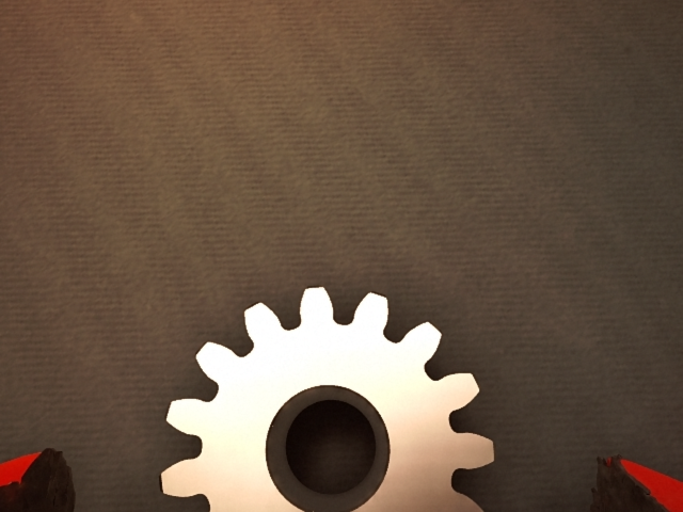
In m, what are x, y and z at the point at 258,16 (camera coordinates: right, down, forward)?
(-0.017, -0.050, 0.124)

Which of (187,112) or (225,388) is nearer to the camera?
(225,388)

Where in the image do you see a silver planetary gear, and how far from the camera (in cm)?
[286,379], 7.7 cm

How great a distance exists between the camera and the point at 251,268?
10.9 cm

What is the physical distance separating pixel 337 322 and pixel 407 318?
1.2cm

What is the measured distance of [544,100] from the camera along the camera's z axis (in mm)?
119

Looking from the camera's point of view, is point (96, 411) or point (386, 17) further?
point (386, 17)

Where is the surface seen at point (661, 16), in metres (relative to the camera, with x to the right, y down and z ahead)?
(0.066, -0.050, 0.124)

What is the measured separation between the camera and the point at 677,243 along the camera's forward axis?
0.11 meters

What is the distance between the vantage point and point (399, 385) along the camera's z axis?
3.04 inches

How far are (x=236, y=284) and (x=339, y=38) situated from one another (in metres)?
0.06

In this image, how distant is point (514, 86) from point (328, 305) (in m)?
0.07

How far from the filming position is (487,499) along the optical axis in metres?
0.10

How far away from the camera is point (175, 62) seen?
0.397 feet

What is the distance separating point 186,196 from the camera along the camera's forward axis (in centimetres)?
11.3

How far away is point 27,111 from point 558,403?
11.3 centimetres

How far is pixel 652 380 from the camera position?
103mm
